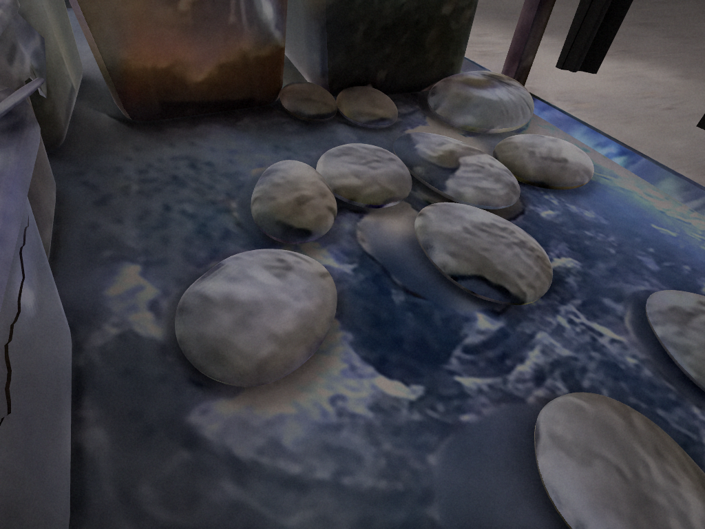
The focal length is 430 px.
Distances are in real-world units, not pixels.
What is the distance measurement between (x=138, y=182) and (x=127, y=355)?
166 mm

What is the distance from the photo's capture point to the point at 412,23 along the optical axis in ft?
1.472

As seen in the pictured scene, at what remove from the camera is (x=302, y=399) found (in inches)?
8.91

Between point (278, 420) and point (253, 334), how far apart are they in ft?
0.148

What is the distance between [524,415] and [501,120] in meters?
0.315

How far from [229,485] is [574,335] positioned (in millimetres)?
218

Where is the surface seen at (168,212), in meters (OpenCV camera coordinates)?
(-0.136, -0.038, 0.321)

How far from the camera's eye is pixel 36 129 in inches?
6.30

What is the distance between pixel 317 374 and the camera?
0.780 feet

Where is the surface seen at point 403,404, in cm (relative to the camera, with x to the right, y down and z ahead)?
(2.7, 7.4, 23.0)

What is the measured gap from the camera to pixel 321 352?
0.248 m

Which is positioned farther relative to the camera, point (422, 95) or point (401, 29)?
point (422, 95)

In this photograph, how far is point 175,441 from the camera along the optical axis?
0.205 metres

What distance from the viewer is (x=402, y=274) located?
29.8 cm

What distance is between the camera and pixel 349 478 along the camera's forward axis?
0.658ft

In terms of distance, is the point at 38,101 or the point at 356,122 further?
the point at 356,122

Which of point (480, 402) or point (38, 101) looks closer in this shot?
point (480, 402)
